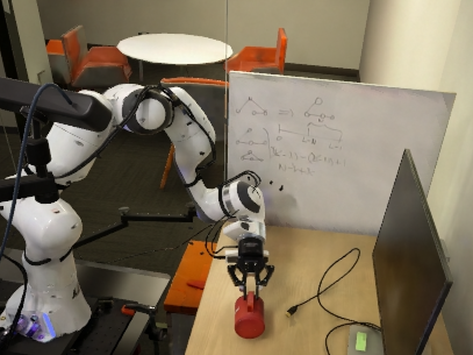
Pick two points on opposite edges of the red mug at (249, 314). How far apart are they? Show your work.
Actual size: about 13.1 cm
Edges: (249, 290), (249, 338)
Size in pixels = 338 - 290 = 48 px
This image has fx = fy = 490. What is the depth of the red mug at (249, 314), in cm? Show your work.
Distance from the camera = focal length * actual size / size in pixels = 490 * 13.1 / 48 = 133.7 cm
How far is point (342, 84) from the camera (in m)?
1.565
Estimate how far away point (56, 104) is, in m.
0.530
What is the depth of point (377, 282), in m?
1.322
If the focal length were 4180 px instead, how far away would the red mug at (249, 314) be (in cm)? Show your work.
Distance from the camera = focal length * actual size / size in pixels = 4180 * 13.1 / 48 = 1140.8 cm
